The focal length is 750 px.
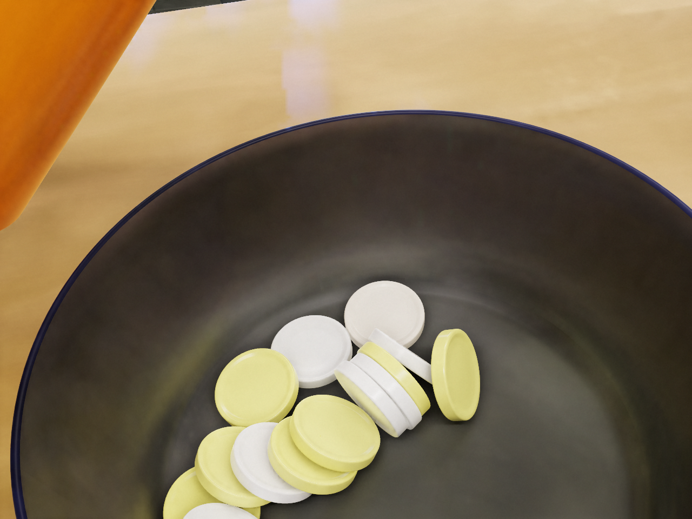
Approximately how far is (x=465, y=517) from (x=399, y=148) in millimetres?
109

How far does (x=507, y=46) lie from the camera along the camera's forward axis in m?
0.36

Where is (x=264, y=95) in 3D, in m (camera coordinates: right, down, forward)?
(-0.039, -0.078, 0.357)

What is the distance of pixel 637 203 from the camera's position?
20.0 cm

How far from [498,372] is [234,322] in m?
0.09

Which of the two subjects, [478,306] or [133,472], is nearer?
[133,472]

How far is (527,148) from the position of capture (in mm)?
219

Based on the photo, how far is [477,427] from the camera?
22.1 centimetres

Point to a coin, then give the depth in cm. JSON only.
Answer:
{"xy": [370, 405], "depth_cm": 21.5}

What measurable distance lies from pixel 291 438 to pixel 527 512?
67mm

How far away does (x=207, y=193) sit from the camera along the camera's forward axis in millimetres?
224

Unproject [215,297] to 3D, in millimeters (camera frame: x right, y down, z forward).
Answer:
(-41, 12, 237)

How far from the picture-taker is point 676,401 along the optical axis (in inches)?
7.64

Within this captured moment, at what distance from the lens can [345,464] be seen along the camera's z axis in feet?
0.67

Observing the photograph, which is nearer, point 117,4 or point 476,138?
point 117,4

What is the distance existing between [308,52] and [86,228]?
145mm

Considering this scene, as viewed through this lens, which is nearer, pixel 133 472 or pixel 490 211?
pixel 133 472

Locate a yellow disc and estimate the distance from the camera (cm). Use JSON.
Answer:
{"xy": [463, 380], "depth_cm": 22.0}

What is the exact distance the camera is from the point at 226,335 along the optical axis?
9.61 inches
